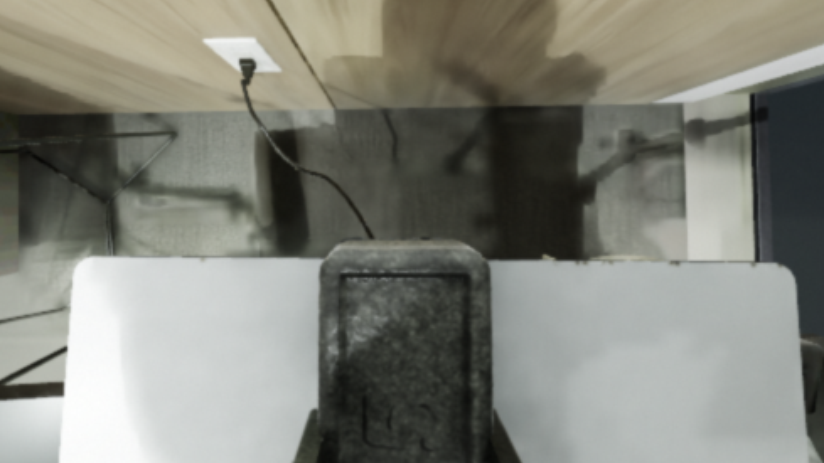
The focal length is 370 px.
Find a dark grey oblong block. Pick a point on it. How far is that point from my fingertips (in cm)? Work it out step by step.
Where the fingertips would meet: pixel (402, 434), depth ≈ 12.0 cm
Dark grey oblong block: pixel (379, 337), depth ≈ 10.5 cm
Forward = object depth - fingertip depth = 10.5 - 12.0 = -1.5 cm
Right of the fingertips ≈ -0.7 cm
Down from the fingertips ≈ -3.8 cm
Distance = sqrt(forward^2 + right^2 + down^2) = sqrt((-1.5)^2 + (-0.7)^2 + (-3.8)^2) = 4.1 cm
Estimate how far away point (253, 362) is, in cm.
15.1
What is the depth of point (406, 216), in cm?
108.9
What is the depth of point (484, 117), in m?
1.09
